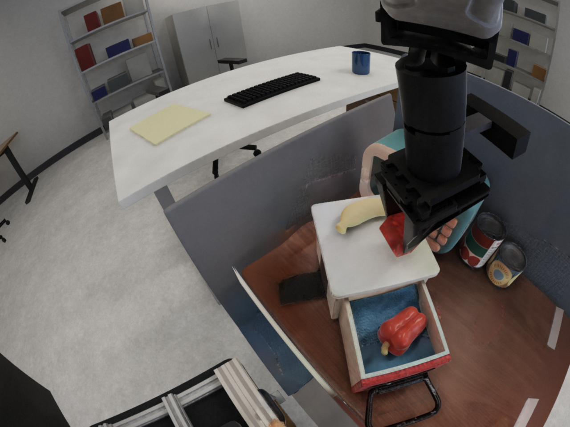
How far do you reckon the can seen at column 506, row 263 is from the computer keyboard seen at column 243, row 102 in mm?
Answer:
817 mm
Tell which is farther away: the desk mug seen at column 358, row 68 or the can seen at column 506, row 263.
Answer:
the desk mug
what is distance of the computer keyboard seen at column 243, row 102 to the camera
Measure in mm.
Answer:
779 mm
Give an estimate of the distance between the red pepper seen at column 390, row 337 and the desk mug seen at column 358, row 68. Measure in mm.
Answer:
1026 mm
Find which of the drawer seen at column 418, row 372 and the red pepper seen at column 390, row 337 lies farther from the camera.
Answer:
the red pepper
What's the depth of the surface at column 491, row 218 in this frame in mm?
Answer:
360 mm
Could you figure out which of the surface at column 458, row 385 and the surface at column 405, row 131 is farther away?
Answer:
the surface at column 458, row 385
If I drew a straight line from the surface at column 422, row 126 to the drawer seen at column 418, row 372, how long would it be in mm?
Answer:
248 mm
